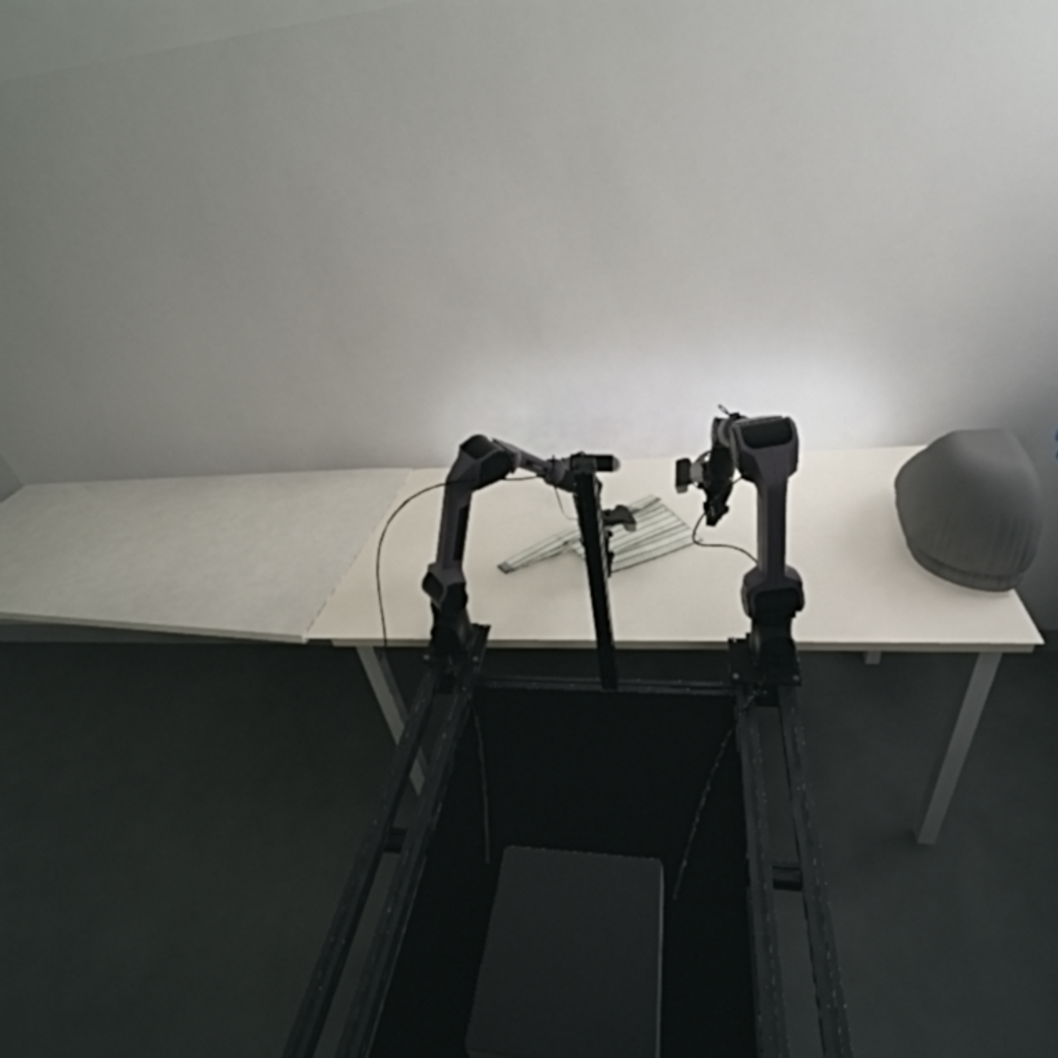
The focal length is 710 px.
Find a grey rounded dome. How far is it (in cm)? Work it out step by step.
Position in the image: (989, 503)
Edges: (969, 429), (969, 588)
Span in the image = 588 − 429 = 159 px
Real span ≈ 31.0 cm
Distance = focal length × real span / span in the image = 710 × 31.0 / 159 = 138.4 cm
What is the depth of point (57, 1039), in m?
1.71
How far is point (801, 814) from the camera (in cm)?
108.3
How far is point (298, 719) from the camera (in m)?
2.41
